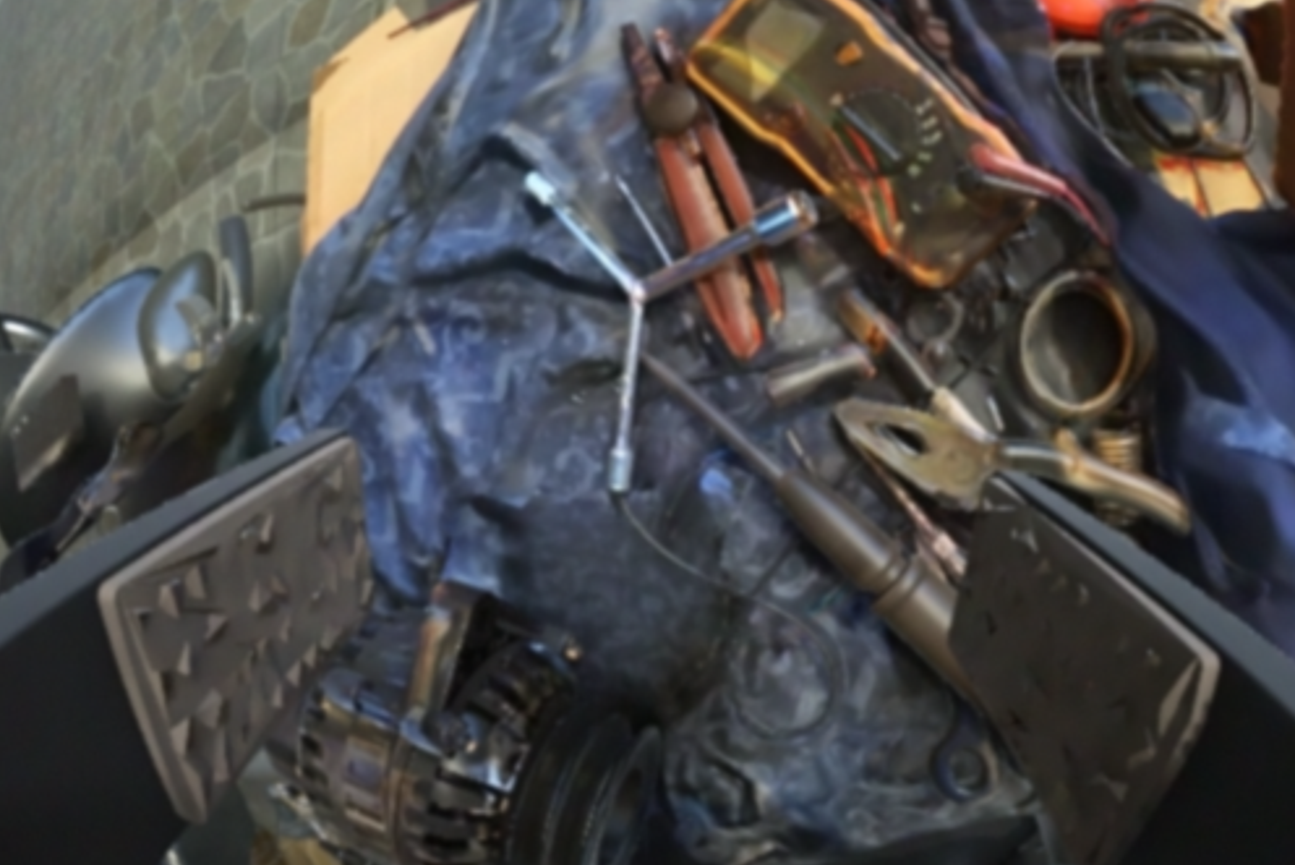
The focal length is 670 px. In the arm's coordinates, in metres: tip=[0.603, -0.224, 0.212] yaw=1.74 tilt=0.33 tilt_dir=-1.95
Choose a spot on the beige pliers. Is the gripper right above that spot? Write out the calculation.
Beige pliers: pixel (941, 466)
Spot straight below the gripper: (814, 444)
Gap right in the image ≈ 0.054 m
Gap up in the image ≈ -0.002 m
Image right, in the arm's axes = (cos(yaw), sin(yaw)) = (cos(1.74), sin(1.74)) = (-0.168, 0.986)
Image up, in the arm's axes = (-sin(yaw), cos(yaw)) = (-0.986, -0.168)
Move = gap right × image right + gap up × image up = 0.054 × (-0.168, 0.986) + (-0.002) × (-0.986, -0.168) = (-0.007, 0.054) m
Goal = tip + move = (0.603, -0.224) + (-0.007, 0.054) = (0.596, -0.170) m
Length of the move = √((-0.007)² + 0.054²) = 0.054 m
Lined up (within 0.02 m)? 0.054 ≥ 0.02, so no
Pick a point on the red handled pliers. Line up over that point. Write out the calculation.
Red handled pliers: pixel (690, 189)
Spot straight below the gripper: (814, 444)
Gap right in the image ≈ -0.061 m
Gap up in the image ≈ 0.111 m
Image right, in the arm's axes = (cos(yaw), sin(yaw)) = (cos(1.74), sin(1.74)) = (-0.168, 0.986)
Image up, in the arm's axes = (-sin(yaw), cos(yaw)) = (-0.986, -0.168)
Move = gap right × image right + gap up × image up = -0.061 × (-0.168, 0.986) + 0.111 × (-0.986, -0.168) = (-0.099, -0.079) m
Goal = tip + move = (0.603, -0.224) + (-0.099, -0.079) = (0.504, -0.303) m
Length of the move = √((-0.099)² + (-0.079)²) = 0.127 m
Lined up before the move (within 0.02 m)? 0.127 ≥ 0.02, so no
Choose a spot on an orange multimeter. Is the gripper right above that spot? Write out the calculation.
Orange multimeter: pixel (836, 100)
Spot straight below the gripper: (814, 444)
Gap right in the image ≈ 0.004 m
Gap up in the image ≈ 0.143 m
Image right, in the arm's axes = (cos(yaw), sin(yaw)) = (cos(1.74), sin(1.74)) = (-0.168, 0.986)
Image up, in the arm's axes = (-sin(yaw), cos(yaw)) = (-0.986, -0.168)
Move = gap right × image right + gap up × image up = 0.004 × (-0.168, 0.986) + 0.143 × (-0.986, -0.168) = (-0.142, -0.020) m
Goal = tip + move = (0.603, -0.224) + (-0.142, -0.020) = (0.461, -0.244) m
Length of the move = √((-0.142)² + (-0.020)²) = 0.143 m
Lined up (within 0.02 m)? 0.143 ≥ 0.02, so no
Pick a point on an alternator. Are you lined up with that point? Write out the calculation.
Alternator: pixel (413, 699)
Spot straight below the gripper: (814, 444)
Gap right in the image ≈ -0.126 m
Gap up in the image ≈ -0.099 m
Image right, in the arm's axes = (cos(yaw), sin(yaw)) = (cos(1.74), sin(1.74)) = (-0.168, 0.986)
Image up, in the arm's axes = (-sin(yaw), cos(yaw)) = (-0.986, -0.168)
Move = gap right × image right + gap up × image up = -0.126 × (-0.168, 0.986) + (-0.099) × (-0.986, -0.168) = (0.119, -0.108) m
Goal = tip + move = (0.603, -0.224) + (0.119, -0.108) = (0.722, -0.332) m
Length of the move = √(0.119² + (-0.108)²) = 0.161 m
Lined up (within 0.02 m)? 0.161 ≥ 0.02, so no
